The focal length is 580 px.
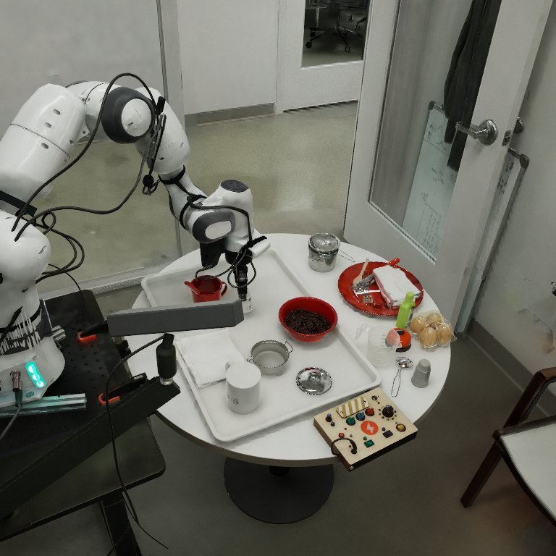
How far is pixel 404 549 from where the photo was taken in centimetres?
190.5

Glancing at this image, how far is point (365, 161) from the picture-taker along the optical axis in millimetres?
2914

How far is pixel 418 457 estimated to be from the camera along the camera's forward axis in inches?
86.07

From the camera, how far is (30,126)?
1.00 meters

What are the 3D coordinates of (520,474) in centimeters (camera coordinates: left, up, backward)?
(-69.3, -56.1, -166.6)

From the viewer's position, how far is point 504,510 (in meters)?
2.03

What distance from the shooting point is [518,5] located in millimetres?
1872

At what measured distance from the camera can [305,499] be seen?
2.02 metres

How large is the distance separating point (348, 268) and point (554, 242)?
853 millimetres

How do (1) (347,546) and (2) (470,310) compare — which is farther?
(2) (470,310)

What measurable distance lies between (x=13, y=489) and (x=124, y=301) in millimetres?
2056

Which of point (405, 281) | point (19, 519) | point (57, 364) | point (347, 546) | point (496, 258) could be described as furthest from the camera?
point (496, 258)

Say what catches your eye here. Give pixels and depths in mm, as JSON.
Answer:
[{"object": "white red-edged napkin", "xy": [392, 277], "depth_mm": 1778}, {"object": "red plate", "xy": [350, 294], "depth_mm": 1745}, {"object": "chair", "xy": [539, 481], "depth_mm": 1660}, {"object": "white mug", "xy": [237, 400], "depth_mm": 1361}, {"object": "silver pot", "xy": [271, 357], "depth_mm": 1541}, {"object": "wooden busy board", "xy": [384, 431], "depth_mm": 1339}]

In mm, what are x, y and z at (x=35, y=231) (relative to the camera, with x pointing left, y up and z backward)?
(406, 78, -976)

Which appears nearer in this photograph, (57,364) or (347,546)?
(57,364)

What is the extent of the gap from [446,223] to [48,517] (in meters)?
1.92

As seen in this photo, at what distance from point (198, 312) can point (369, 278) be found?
1139 mm

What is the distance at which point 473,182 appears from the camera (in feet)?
7.39
